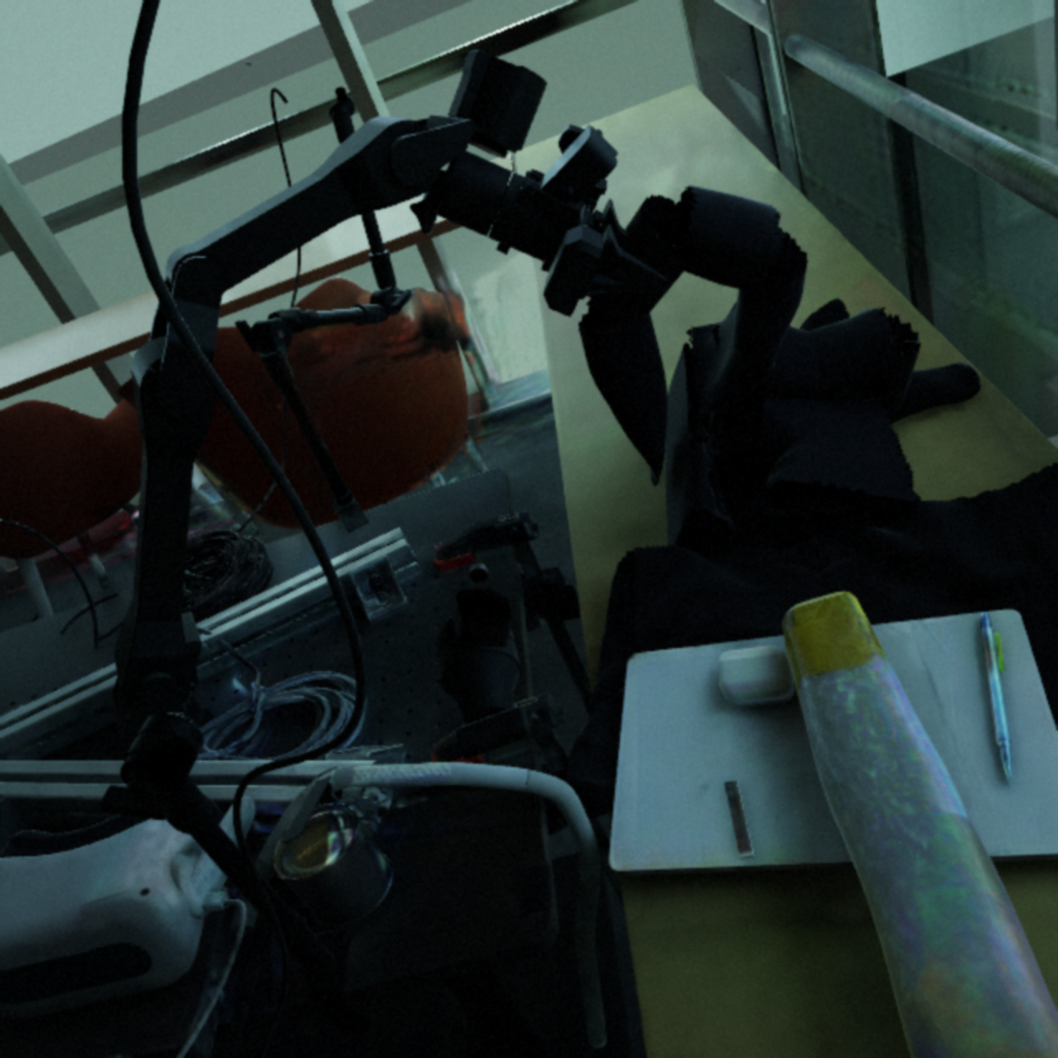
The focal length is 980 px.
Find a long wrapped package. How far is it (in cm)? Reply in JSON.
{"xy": [933, 883], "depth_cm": 52.6}
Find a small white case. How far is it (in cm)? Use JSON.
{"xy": [756, 688], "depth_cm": 72.6}
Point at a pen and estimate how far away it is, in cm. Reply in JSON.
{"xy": [996, 668], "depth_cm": 68.0}
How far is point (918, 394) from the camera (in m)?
0.99
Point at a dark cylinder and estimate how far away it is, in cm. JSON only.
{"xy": [347, 895], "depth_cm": 67.1}
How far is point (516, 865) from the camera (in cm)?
67.8
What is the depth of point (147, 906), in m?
0.62
